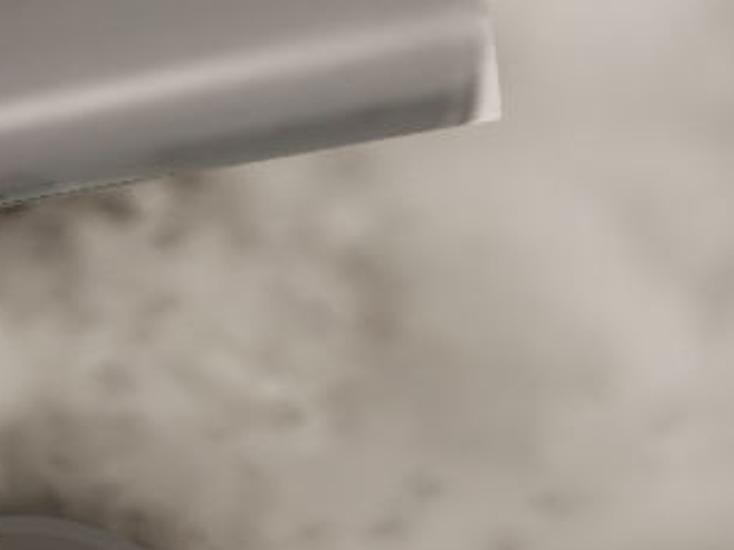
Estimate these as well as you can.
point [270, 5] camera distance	94 mm
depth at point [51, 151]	99 mm
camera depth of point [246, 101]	98 mm
